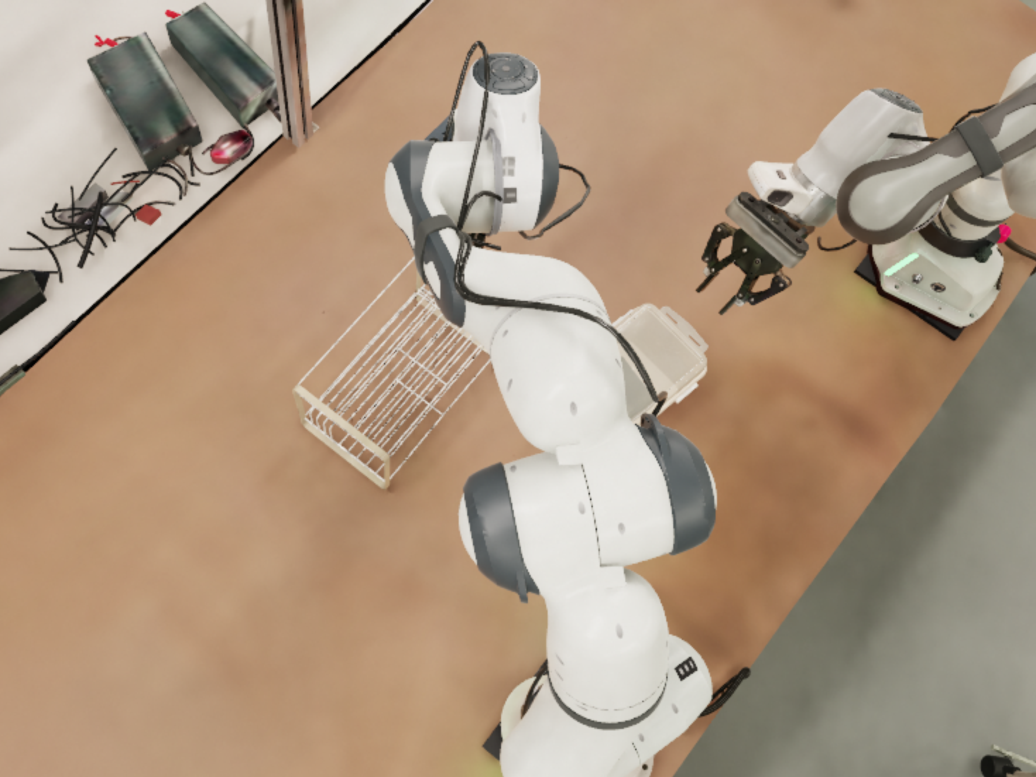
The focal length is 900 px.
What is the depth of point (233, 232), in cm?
156.5
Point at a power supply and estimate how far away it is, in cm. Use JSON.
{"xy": [198, 28], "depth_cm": 163.3}
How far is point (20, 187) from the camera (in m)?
1.581
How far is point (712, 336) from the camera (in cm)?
153.8
